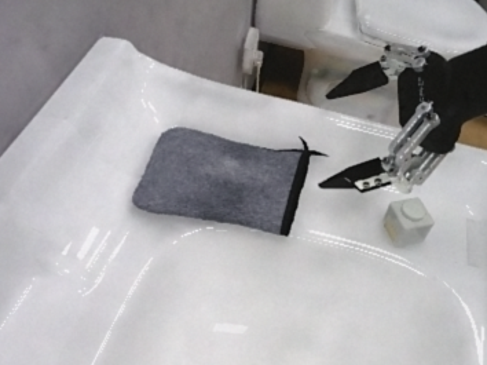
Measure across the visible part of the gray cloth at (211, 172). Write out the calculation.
True size ≈ 14.8 cm
Opposite edges: (148, 161), (302, 188)
Size in the image = √((302 − 148)² + (188 − 161)²) = 156 px
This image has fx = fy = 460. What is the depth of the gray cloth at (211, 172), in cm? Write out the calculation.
Distance from the camera = focal length × true size ÷ size in the image = 460 × 14.8 ÷ 156 = 43.6 cm
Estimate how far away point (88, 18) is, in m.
0.47
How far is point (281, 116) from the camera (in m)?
0.49
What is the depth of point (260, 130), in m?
0.50
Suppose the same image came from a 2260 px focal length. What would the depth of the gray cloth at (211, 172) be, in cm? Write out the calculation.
Distance from the camera = focal length × true size ÷ size in the image = 2260 × 14.8 ÷ 156 = 214.4 cm
